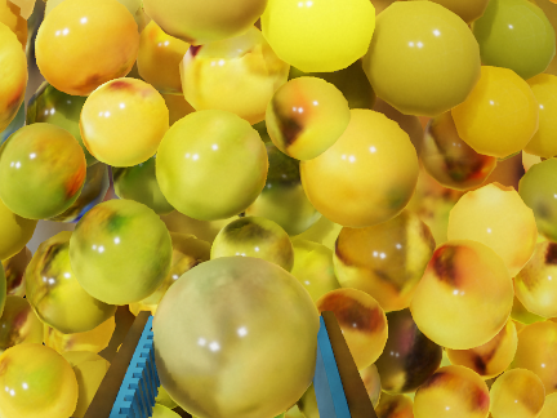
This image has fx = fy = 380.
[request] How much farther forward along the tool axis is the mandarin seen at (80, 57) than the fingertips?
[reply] 46 mm.
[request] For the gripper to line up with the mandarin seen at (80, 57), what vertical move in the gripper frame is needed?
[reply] 89 mm up.
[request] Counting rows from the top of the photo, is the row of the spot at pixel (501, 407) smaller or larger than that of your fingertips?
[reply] Larger.
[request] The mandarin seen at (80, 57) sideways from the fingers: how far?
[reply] 60 mm to the left.
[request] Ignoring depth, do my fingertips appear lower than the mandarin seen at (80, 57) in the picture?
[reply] Yes.
